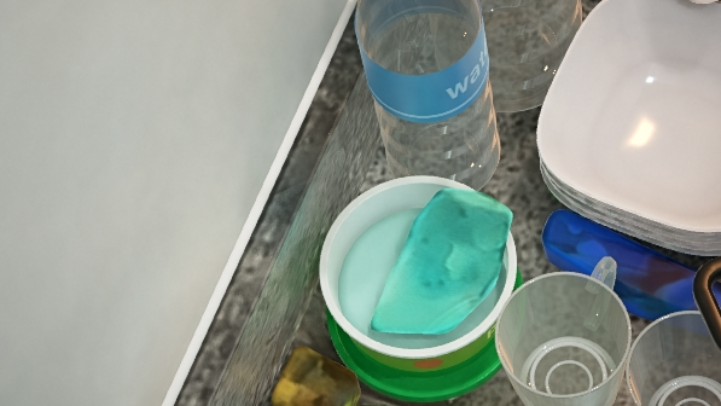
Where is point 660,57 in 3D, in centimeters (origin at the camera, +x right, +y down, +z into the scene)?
(18.5, -9.0, 181.0)

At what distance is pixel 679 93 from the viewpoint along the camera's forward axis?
180.7cm

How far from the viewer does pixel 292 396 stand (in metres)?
1.770

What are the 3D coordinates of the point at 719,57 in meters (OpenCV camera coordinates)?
(0.220, -0.089, 1.797)

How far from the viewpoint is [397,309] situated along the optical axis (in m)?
1.758

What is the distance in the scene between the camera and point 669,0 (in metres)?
1.788

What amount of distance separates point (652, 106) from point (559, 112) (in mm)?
69

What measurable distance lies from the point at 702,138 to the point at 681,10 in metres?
0.079

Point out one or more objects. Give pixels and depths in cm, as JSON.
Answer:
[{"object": "clear cup", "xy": [567, 349], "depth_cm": 177.6}, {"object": "white bowl", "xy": [696, 96], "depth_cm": 180.5}]

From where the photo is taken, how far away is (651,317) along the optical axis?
178.1cm

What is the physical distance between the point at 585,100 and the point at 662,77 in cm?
5.5

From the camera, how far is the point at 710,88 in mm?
1803

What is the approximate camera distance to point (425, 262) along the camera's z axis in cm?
175.6

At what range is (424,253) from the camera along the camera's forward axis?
1758 mm
